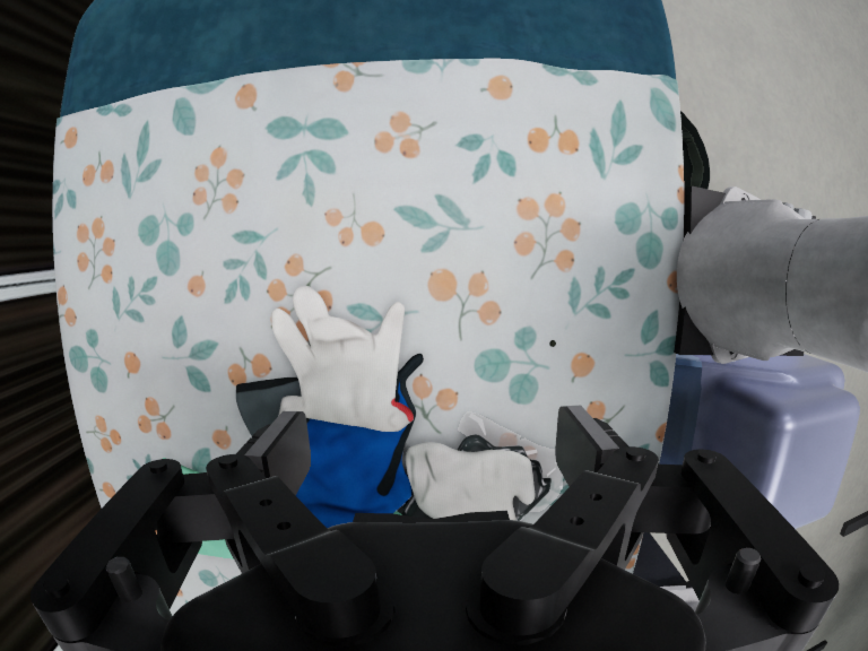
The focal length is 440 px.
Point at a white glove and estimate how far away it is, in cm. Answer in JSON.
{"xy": [364, 359], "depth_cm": 39.2}
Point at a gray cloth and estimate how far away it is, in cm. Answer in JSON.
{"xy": [261, 400], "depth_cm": 40.1}
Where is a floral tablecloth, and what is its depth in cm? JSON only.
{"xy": [167, 181], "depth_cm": 36.5}
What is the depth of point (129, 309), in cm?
38.6
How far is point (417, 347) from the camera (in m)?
0.40
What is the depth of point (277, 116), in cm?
35.9
